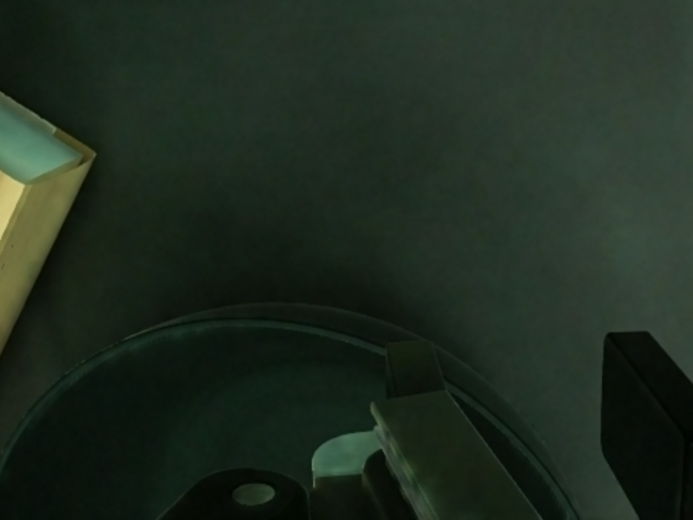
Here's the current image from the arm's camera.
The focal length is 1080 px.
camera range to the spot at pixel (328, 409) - 0.330 m
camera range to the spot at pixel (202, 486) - 0.122 m
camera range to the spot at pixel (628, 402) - 0.159 m
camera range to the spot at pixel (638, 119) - 0.286 m
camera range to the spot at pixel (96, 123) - 0.321 m
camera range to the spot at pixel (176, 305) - 0.333 m
